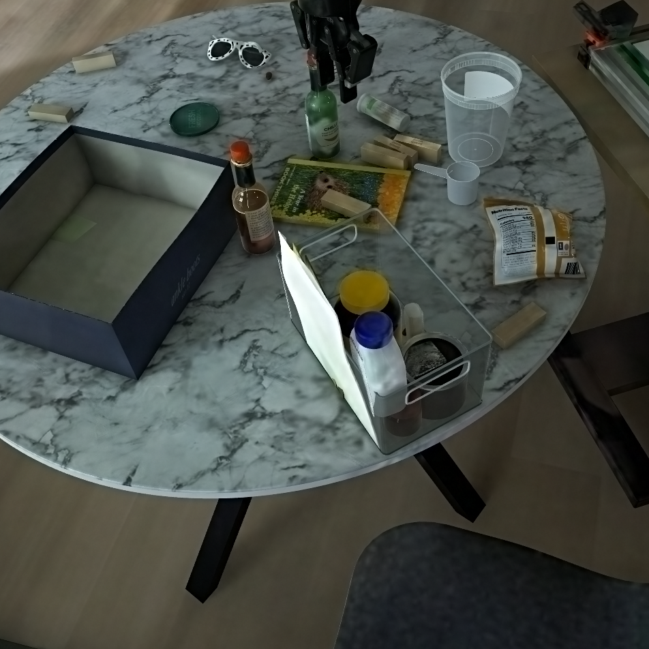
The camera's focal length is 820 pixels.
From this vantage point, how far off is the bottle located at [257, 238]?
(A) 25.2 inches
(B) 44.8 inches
(B)

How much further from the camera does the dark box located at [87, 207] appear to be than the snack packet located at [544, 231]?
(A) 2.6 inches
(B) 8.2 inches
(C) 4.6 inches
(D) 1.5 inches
(B)

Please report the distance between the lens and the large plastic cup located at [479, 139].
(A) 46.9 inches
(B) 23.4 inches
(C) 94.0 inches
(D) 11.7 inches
(A)

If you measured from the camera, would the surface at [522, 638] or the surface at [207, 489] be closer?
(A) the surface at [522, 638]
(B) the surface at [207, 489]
(B)

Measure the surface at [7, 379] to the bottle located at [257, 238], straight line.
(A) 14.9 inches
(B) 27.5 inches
(A)

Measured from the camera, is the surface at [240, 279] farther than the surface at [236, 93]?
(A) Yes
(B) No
(B)

